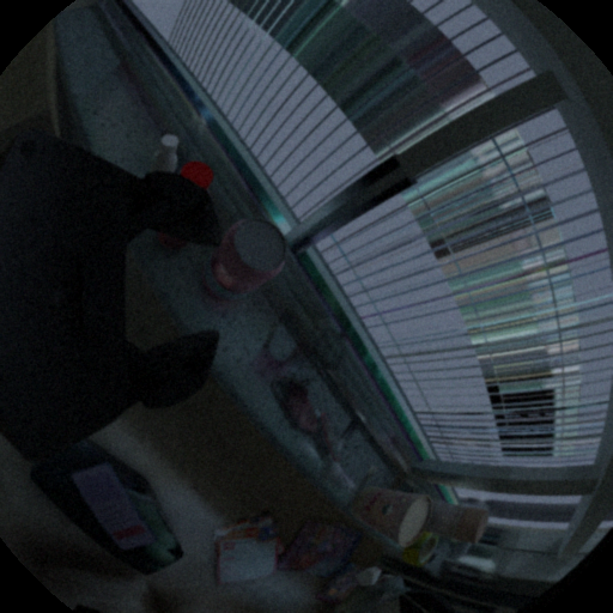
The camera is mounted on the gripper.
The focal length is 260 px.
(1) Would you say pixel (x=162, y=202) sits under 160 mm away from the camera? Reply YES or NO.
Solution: YES
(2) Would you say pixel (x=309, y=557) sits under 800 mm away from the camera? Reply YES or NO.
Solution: YES
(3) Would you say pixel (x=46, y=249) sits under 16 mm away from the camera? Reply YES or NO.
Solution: NO
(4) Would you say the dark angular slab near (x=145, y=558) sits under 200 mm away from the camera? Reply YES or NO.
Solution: NO
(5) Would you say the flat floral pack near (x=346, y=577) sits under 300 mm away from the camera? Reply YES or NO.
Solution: NO
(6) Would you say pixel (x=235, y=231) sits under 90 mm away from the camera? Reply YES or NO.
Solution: NO
